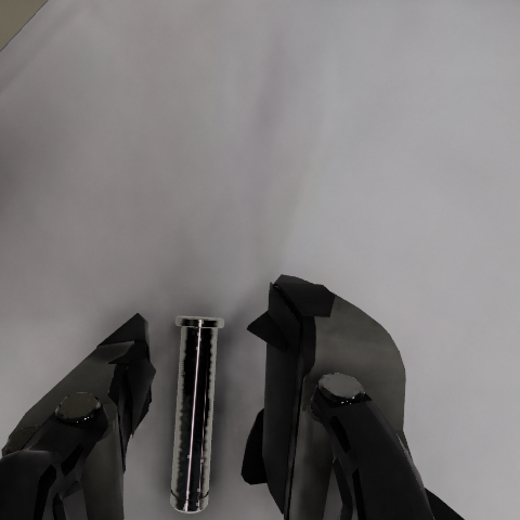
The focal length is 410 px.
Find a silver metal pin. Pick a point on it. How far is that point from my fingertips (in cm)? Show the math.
Where the fingertips would meet: at (205, 342), depth ≈ 12.9 cm
Silver metal pin: at (197, 353), depth ≈ 12.7 cm
Ahead = object depth − fingertip depth = 12.7 − 12.9 = -0.2 cm
Right of the fingertips ≈ -0.2 cm
Down from the fingertips ≈ 0.3 cm
Straight-line distance = √(ahead² + right² + down²) = √((-0.2)² + (-0.2)² + 0.3²) = 0.4 cm
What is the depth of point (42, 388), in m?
0.14
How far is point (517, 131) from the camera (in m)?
0.16
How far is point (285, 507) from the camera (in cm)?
10.2
